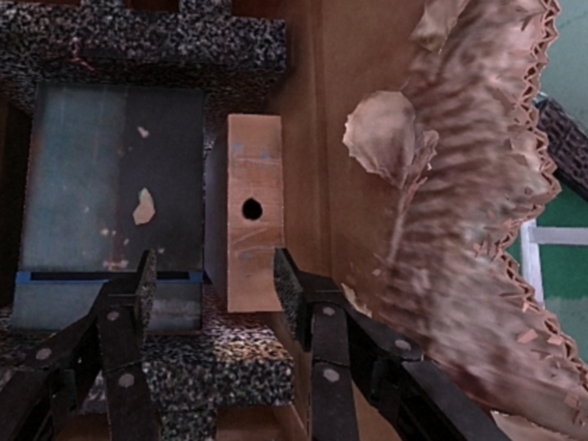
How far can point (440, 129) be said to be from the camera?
5.98 inches

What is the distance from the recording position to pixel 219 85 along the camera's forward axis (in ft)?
0.965

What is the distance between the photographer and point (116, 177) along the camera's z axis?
0.911ft

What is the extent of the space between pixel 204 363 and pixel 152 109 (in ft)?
0.744

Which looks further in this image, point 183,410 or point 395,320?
point 183,410

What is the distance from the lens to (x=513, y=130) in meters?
0.136

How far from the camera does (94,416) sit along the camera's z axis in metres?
0.306

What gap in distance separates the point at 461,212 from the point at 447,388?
0.235 ft

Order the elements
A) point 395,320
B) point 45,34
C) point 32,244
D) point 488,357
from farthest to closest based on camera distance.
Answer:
point 32,244
point 45,34
point 395,320
point 488,357

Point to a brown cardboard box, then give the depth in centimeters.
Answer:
(243, 191), 30.0 centimeters

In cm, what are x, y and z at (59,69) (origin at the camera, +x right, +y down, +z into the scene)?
(-20.3, -13.1, 22.4)

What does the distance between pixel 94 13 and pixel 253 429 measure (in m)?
0.384

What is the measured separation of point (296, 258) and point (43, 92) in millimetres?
281

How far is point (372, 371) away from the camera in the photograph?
0.116m

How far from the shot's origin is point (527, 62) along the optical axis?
0.132 metres

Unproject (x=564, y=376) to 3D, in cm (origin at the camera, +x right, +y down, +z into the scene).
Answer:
(8.0, 4.6, 14.5)

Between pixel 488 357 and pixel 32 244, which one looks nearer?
pixel 488 357

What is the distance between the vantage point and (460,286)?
15.2 centimetres
